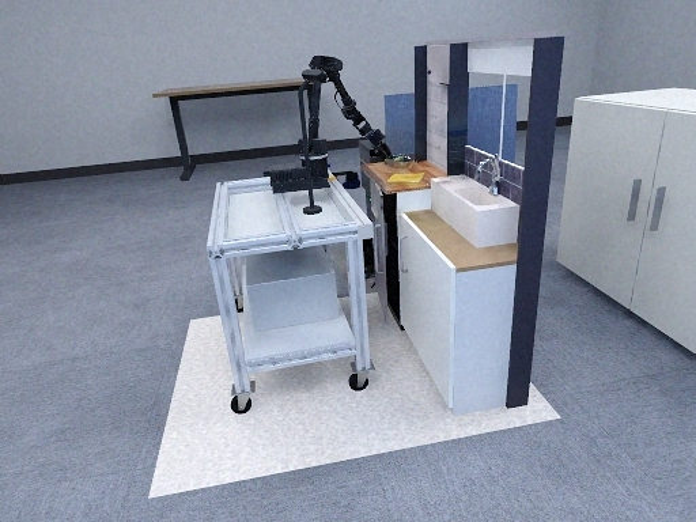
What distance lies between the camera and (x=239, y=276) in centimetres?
188.5

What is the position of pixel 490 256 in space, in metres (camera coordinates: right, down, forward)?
(0.354, -0.012, 1.201)

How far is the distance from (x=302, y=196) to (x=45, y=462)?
1.070 m

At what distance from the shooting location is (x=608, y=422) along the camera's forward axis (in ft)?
4.168

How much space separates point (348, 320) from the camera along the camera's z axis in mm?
1840

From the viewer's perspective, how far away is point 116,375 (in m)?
1.616

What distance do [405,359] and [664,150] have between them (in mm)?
1012

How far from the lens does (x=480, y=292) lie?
46.81 inches

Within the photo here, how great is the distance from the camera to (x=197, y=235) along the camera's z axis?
2.852m

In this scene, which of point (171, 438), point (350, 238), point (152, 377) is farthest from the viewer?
point (152, 377)

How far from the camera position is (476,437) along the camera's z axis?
1255 mm

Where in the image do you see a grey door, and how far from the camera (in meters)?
[382,233], 1.594 meters

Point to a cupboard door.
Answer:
(428, 329)

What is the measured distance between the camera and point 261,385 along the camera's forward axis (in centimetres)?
151.3

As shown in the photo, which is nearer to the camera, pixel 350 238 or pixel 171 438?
pixel 350 238

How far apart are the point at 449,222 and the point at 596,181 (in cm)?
72.0

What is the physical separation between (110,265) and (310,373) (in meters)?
1.516

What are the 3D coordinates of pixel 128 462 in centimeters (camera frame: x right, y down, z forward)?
(-57.3, 52.7, 125.8)

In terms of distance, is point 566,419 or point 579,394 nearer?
point 566,419
